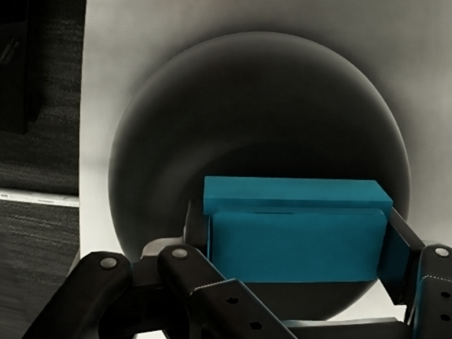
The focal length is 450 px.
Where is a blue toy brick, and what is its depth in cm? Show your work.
Location: (332, 220)
Endpoints: (210, 228), (385, 232)
Size in pixels = √((385 - 210)² + (232 - 228)²) = 175 px
Real size ≈ 5.9 cm
Depth = focal length · real size / size in pixels = 450 · 5.9 / 175 = 15.2 cm
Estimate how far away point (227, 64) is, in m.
0.191
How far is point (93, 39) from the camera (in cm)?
22.7
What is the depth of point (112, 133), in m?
0.246
